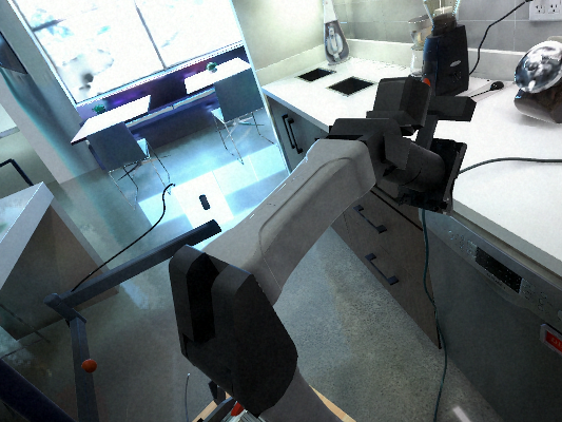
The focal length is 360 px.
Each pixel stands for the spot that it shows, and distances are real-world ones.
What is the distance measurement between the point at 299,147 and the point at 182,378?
1391 mm

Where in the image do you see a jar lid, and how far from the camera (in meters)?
[527,75], 0.969 meters

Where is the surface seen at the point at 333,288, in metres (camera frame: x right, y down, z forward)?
(0.282, 0.413, 1.933)

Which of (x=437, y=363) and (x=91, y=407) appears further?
(x=437, y=363)

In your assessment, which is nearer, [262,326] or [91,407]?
[262,326]

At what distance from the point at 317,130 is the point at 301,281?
2.812 feet

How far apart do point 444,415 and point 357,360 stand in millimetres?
380

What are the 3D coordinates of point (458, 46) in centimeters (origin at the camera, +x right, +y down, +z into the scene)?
(61.7, -57.0, 125.3)

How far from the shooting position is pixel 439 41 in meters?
1.24

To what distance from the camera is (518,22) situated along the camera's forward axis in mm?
1180

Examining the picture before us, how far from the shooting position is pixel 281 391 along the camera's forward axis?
307mm

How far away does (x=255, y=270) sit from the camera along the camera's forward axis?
277 millimetres

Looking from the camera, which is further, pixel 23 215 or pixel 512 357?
pixel 23 215

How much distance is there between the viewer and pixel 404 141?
0.40 metres

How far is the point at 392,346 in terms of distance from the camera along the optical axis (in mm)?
1553

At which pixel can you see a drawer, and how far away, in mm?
(396, 283), 1568 mm

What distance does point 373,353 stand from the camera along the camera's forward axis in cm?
155.3

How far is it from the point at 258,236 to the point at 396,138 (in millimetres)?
196

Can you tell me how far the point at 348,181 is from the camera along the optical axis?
1.162ft
